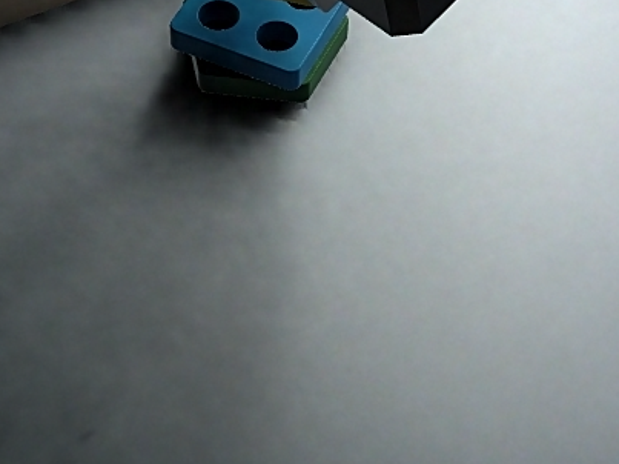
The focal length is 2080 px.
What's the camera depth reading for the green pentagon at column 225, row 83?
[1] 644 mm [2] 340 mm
1
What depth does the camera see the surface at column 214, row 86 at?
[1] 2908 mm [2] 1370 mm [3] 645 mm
3
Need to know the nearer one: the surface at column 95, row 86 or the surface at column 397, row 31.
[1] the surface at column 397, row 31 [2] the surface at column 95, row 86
1
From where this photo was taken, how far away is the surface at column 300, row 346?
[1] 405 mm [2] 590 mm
2
